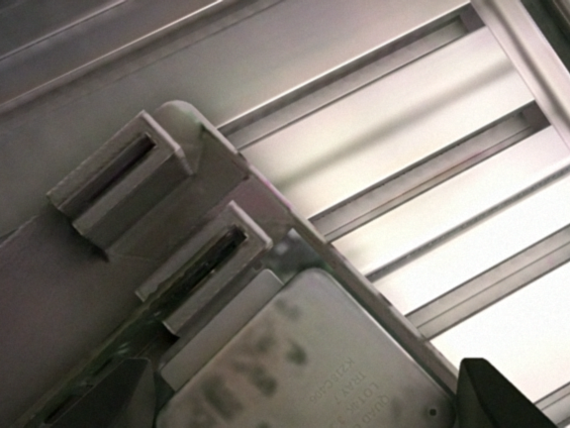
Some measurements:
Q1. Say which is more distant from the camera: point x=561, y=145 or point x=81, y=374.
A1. Point x=561, y=145

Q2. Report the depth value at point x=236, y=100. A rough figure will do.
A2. Roughly 0.23 m

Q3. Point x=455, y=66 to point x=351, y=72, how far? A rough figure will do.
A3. Roughly 0.04 m

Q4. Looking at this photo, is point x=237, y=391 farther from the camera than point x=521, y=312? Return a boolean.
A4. False

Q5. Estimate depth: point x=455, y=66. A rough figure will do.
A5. Roughly 0.23 m

